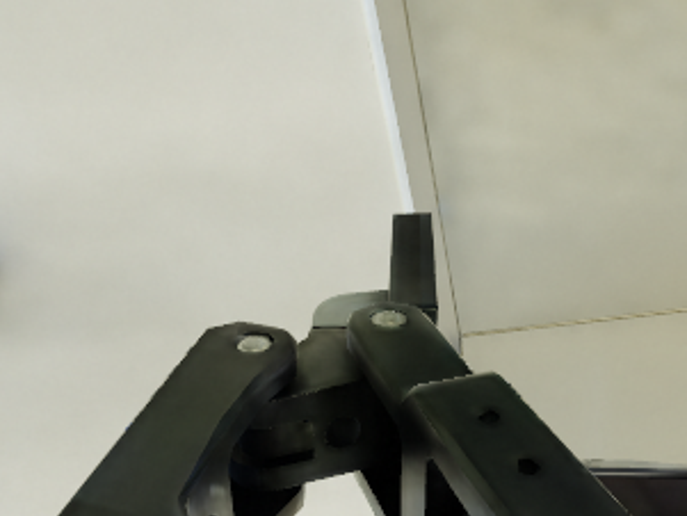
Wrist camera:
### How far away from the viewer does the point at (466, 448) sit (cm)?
8.8 centimetres.

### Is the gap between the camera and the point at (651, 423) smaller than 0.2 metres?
Nope.

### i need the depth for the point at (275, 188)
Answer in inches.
10.5 inches.

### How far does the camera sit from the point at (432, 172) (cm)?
45.6 centimetres.

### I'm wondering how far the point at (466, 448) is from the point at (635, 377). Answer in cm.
41.7 centimetres.

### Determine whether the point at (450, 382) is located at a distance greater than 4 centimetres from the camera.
Yep.

